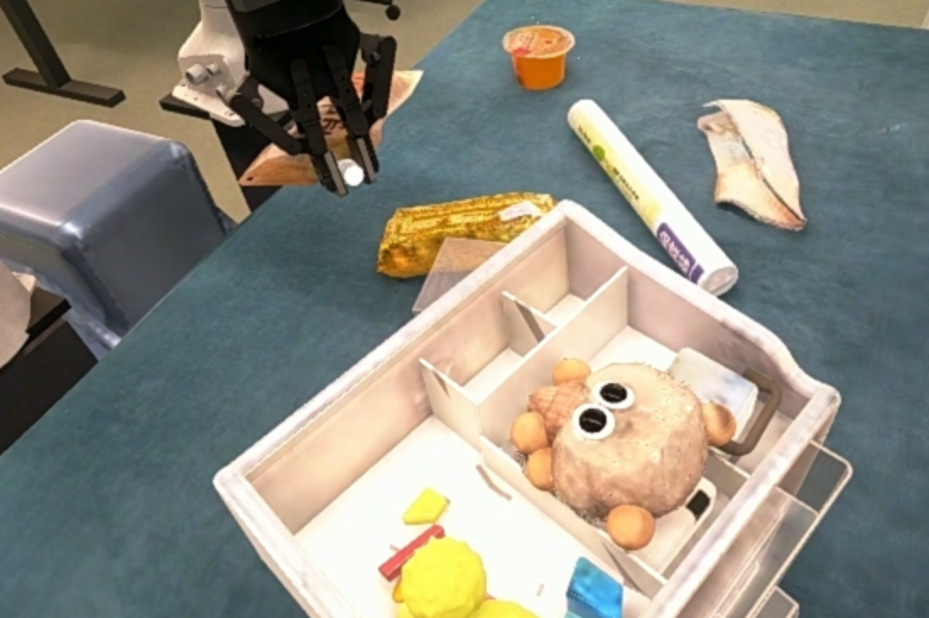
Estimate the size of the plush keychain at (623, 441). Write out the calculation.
Real size: about 7.3 cm
Opposite edges: (545, 386), (692, 491)
Size in pixels = sqrt((692 - 545)^2 + (491 - 386)^2) = 181 px
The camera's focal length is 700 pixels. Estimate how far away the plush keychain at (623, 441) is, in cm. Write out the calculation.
Depth = focal length * real size / size in pixels = 700 * 7.3 / 181 = 28.2 cm
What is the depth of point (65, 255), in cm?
78.1
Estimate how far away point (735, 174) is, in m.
0.751
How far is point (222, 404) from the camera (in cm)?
61.1
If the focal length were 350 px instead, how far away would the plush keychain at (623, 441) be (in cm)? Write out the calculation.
Depth = focal length * real size / size in pixels = 350 * 7.3 / 181 = 14.1 cm
